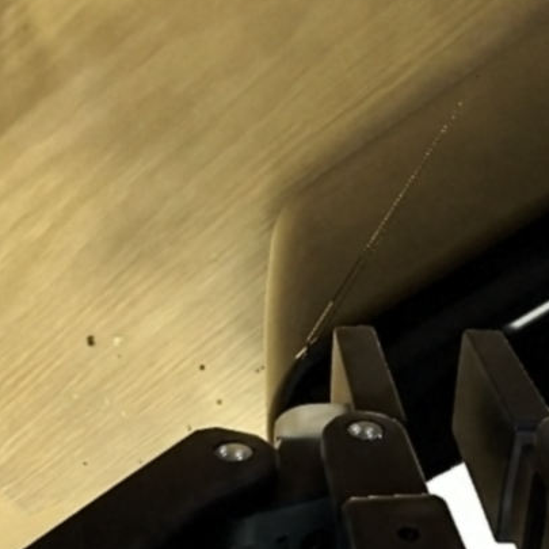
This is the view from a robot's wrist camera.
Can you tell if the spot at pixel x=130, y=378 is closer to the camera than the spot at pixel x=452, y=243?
No.

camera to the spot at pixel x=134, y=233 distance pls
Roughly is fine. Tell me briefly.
About 16 inches.

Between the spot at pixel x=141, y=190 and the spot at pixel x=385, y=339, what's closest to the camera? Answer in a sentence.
The spot at pixel x=385, y=339 is the nearer one.

